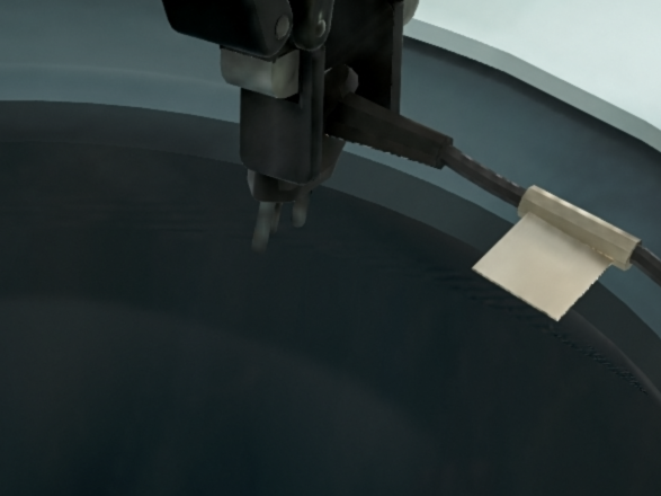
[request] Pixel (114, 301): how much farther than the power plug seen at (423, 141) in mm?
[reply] About 377 millimeters.
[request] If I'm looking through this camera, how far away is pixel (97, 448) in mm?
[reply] About 975 millimeters.
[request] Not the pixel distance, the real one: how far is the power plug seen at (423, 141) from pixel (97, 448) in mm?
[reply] About 446 millimeters.
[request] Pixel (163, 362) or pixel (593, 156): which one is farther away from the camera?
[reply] Pixel (163, 362).
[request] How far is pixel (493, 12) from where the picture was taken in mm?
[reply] About 851 millimeters.
